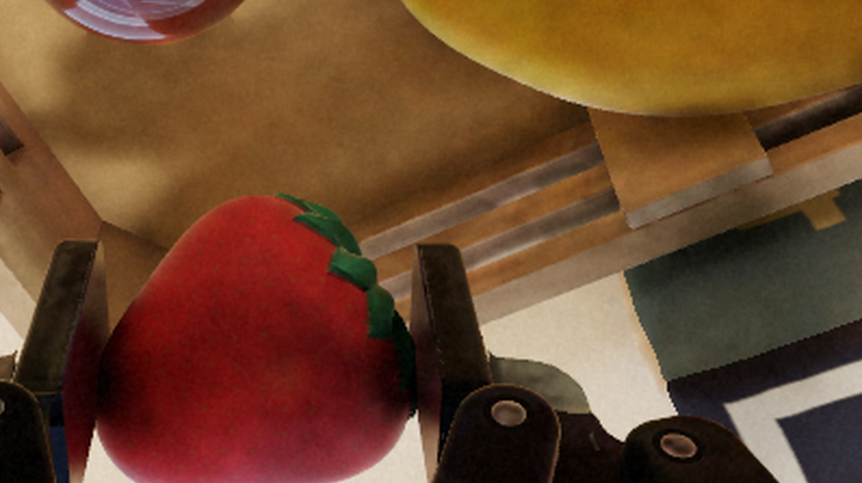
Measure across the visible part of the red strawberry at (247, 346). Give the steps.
Actual size ≈ 4.6 cm
Endpoints: (100, 358), (411, 334)
Apparent size = sqrt((411 - 100)^2 + (358 - 334)^2) = 312 px
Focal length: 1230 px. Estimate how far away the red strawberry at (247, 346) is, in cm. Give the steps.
Distance = focal length * actual size / apparent size = 1230 * 4.6 / 312 = 18.1 cm
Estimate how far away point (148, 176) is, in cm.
31.4
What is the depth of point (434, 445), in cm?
16.1
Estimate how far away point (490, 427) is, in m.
0.142
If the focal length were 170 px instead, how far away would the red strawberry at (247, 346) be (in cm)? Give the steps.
Distance = focal length * actual size / apparent size = 170 * 4.6 / 312 = 2.5 cm
